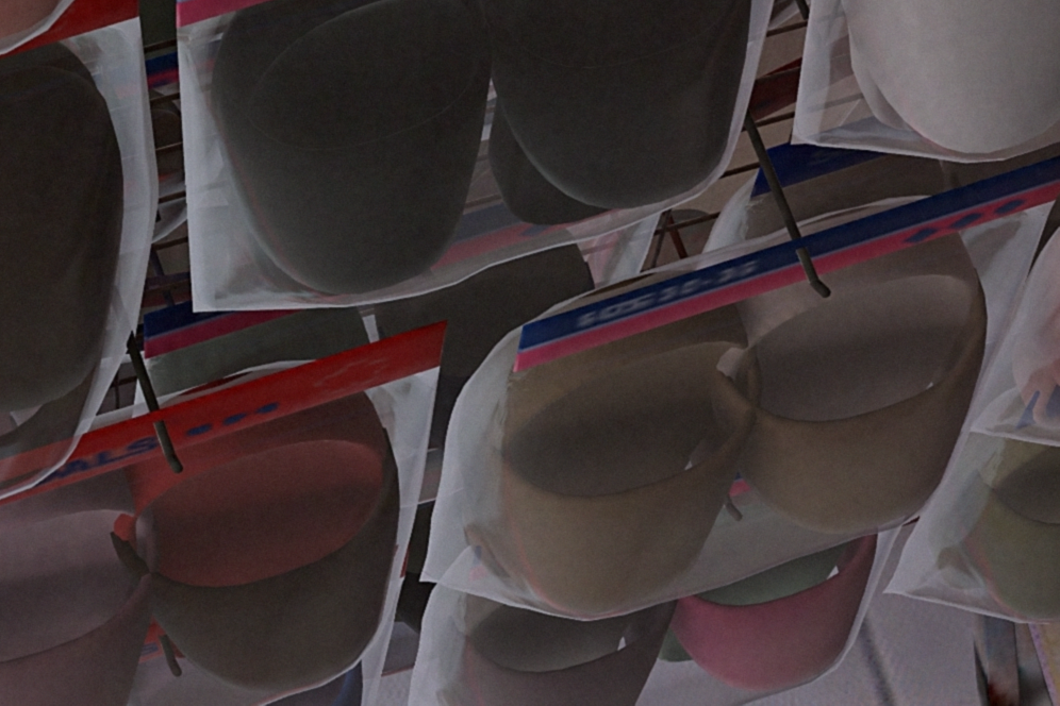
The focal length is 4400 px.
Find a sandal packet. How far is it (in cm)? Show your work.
Pixel: (811, 429)
Endpoints: (434, 508), (1009, 324)
Apparent span = sqrt((1009 - 434)^2 + (508 - 324)^2) = 604 px
True span: about 24.0 cm
Distance = focal length * true span / apparent span = 4400 * 24.0 / 604 = 174.8 cm
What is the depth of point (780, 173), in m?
1.74
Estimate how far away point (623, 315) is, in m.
1.62
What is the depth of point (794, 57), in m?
2.77
